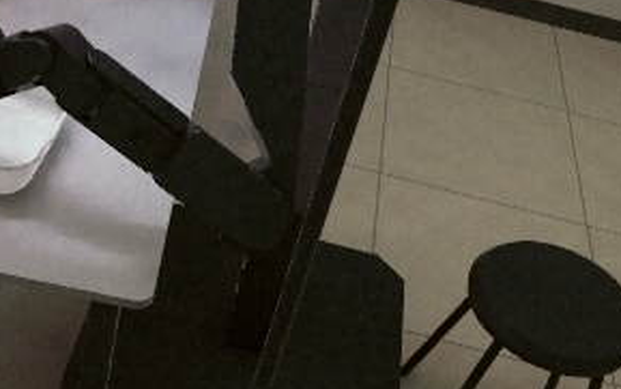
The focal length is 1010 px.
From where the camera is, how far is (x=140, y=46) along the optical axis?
1705 millimetres

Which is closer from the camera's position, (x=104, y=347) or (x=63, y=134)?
(x=104, y=347)

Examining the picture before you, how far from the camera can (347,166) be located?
9.394 ft

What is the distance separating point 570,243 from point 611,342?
1019mm

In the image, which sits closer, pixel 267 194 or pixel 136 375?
pixel 267 194

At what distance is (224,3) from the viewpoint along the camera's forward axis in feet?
6.83

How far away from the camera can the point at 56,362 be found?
2074 millimetres

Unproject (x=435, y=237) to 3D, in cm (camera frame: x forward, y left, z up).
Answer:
(270.9, -32.8, -11.4)

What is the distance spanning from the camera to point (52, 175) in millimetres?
1393

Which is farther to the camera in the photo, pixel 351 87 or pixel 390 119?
pixel 390 119

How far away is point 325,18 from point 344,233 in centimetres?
122.6

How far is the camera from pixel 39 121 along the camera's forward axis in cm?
147.1

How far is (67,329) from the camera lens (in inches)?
84.61

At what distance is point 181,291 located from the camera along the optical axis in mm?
1967

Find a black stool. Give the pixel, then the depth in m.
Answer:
[579, 329], 1.840 m

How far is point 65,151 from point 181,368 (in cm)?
54.7

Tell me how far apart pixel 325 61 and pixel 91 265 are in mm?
475

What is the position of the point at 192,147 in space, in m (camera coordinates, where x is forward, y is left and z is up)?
(1.194, 0.140, 0.056)
